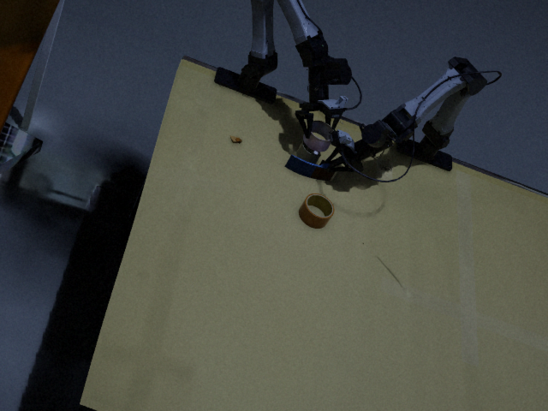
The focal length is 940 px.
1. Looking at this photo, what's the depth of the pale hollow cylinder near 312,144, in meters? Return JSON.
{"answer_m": 2.74}
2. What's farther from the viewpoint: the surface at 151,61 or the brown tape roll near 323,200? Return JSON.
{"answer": "surface at 151,61"}
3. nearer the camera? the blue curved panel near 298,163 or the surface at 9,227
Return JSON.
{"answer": "blue curved panel near 298,163"}
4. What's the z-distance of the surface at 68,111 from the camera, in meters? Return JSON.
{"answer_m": 3.77}
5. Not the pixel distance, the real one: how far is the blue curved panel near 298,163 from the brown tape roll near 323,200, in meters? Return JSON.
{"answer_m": 0.14}
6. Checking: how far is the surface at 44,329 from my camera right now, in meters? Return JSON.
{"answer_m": 3.12}
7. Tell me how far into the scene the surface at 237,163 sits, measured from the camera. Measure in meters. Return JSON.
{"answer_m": 2.72}
